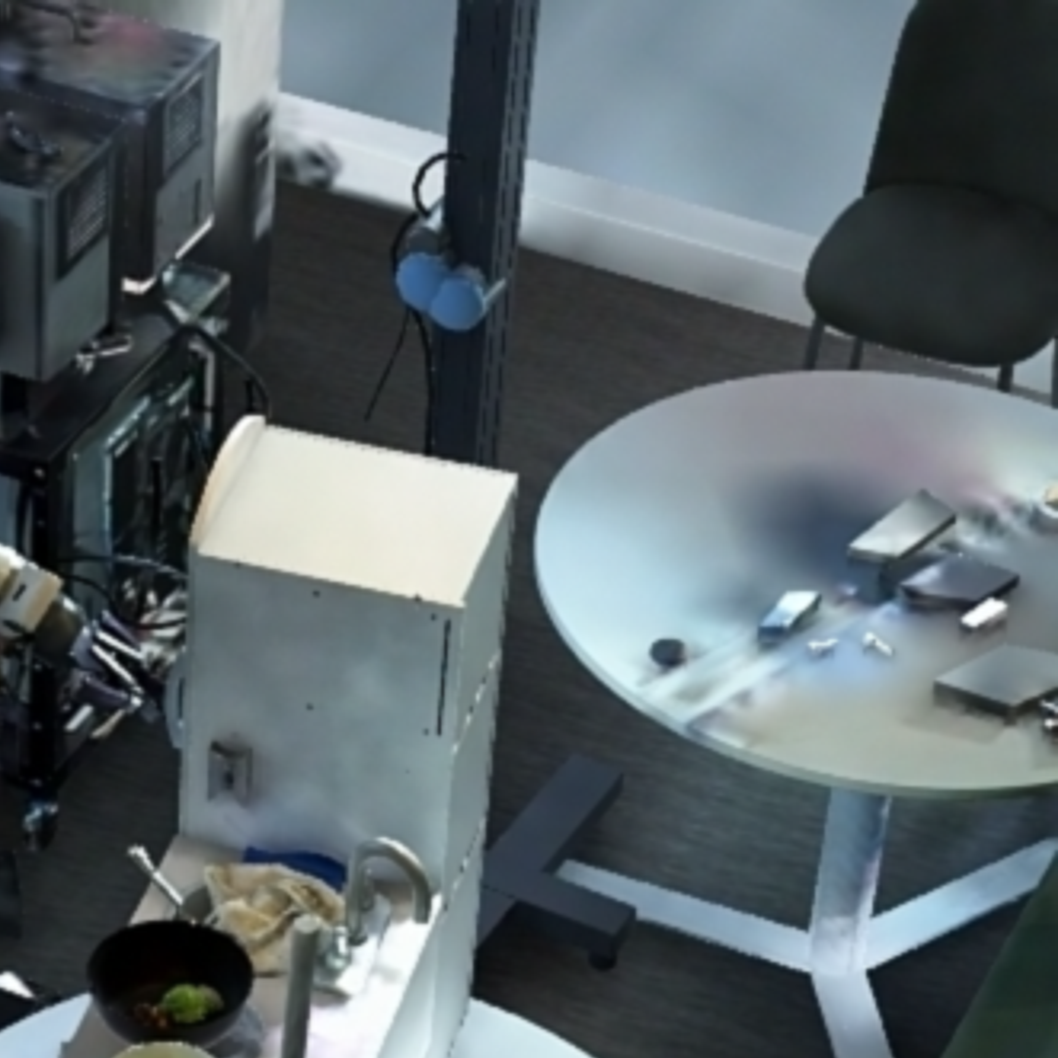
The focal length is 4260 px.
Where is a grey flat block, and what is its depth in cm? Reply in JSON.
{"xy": [918, 583], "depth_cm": 581.5}
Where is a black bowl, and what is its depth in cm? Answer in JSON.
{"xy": [177, 957], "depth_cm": 440.0}
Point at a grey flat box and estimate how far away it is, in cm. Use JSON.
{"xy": [976, 685], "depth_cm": 563.1}
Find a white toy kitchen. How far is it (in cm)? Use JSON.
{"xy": [295, 624], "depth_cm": 442.1}
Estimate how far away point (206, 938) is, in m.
4.384
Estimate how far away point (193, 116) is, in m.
6.182
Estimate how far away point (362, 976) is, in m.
4.444
